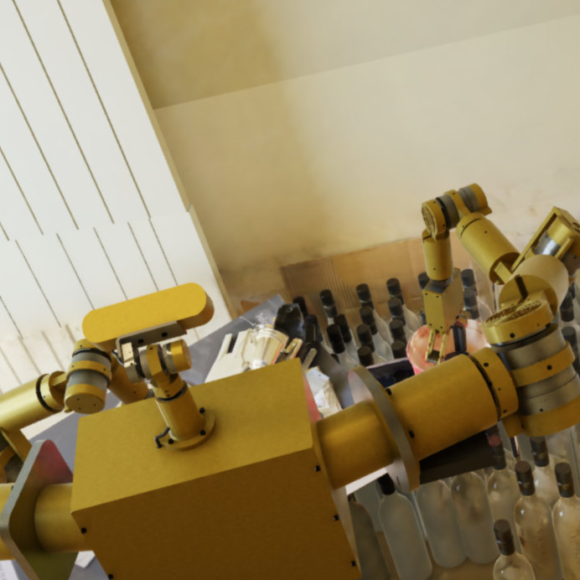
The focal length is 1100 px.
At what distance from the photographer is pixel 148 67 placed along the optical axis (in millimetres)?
2446

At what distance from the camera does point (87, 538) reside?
1.36 meters

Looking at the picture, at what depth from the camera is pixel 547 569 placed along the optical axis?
2.23 metres

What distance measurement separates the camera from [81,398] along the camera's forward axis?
5.507 feet

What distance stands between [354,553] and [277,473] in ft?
0.66

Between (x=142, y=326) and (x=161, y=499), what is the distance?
0.21 meters

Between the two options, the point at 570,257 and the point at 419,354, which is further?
the point at 419,354

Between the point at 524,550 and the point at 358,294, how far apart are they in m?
0.74

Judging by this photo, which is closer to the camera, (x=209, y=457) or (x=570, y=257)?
(x=209, y=457)

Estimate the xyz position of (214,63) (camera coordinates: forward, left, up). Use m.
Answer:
(2.429, 0.165, 0.498)

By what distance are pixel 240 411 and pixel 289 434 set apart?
8.7 cm

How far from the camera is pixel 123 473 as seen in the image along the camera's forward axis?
135.7 cm

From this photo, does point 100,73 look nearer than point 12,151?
Yes

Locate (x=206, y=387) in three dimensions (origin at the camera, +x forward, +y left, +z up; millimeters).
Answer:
(1444, 109, -128)

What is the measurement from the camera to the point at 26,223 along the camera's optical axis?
253.3 centimetres

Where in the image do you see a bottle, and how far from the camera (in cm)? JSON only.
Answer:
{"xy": [442, 524], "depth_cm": 229.6}

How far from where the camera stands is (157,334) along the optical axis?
4.355 ft

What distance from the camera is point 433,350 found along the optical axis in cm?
213.4
